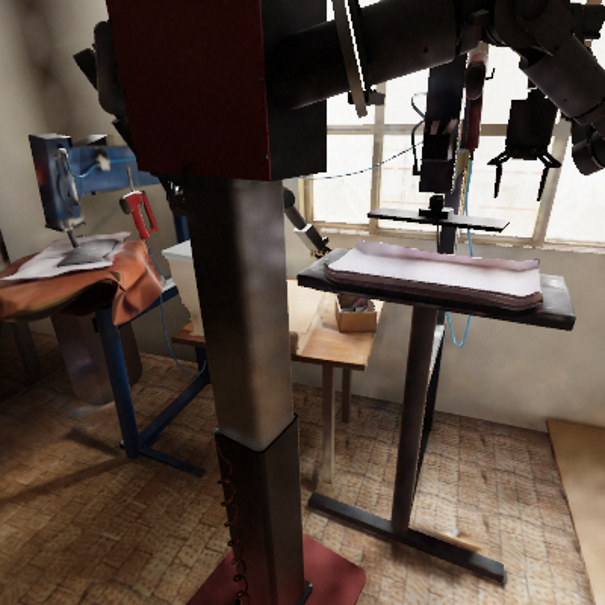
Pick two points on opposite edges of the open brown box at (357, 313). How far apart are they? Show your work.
Real span ≈ 16.4 cm
Opposite edges: (334, 313), (377, 313)
Span in the image = 377 - 334 = 43 px
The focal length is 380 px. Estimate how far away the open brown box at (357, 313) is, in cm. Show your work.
Depth = focal length · real span / span in the image = 380 · 16.4 / 43 = 144.9 cm
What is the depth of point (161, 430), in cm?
198.3
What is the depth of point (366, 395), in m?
2.25
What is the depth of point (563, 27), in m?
0.45
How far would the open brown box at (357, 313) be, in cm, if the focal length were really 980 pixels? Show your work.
Depth = focal length · real span / span in the image = 980 · 16.4 / 43 = 373.8 cm
